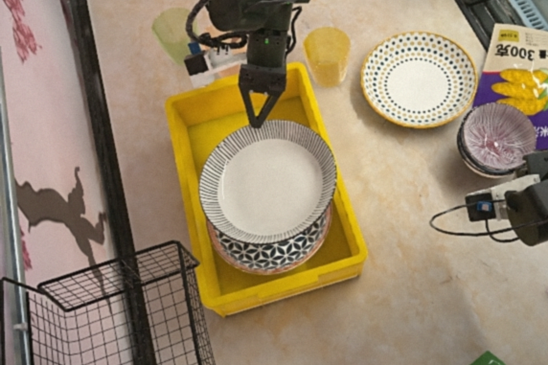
What would you say the width of the white plate seen at (289,194) is?
1. 20.2 centimeters
2. 9.9 centimeters
3. 41.4 centimeters
4. 84.8 centimeters
1. 20.2 centimeters
Planning a pinch grasp on the yellow-rimmed plate seen at (437,72): how wide is it?
1. 4.8 centimeters
2. 9.9 centimeters
3. 20.6 centimeters
3. 20.6 centimeters
Set the gripper width for the translucent yellow cup seen at (322,48): how wide is it?
1. 1.1 centimeters
2. 2.1 centimeters
3. 7.8 centimeters
4. 4.0 centimeters
3. 7.8 centimeters
Give the depth of the yellow-rimmed plate seen at (437,72) relative to the camera.
1. 114.6 centimeters
2. 187.8 centimeters
1. 114.6 centimeters
What's the spatial distance between the white plate seen at (289,194) and the striped bowl seen at (490,142)?
1. 49.7 centimeters
2. 35.1 centimeters
3. 24.8 centimeters
2. 35.1 centimeters
Could you tell me how long the translucent yellow cup seen at (322,48) is in the real world?
1. 33.9 centimeters
2. 11.1 centimeters
3. 59.3 centimeters
4. 19.4 centimeters
2. 11.1 centimeters
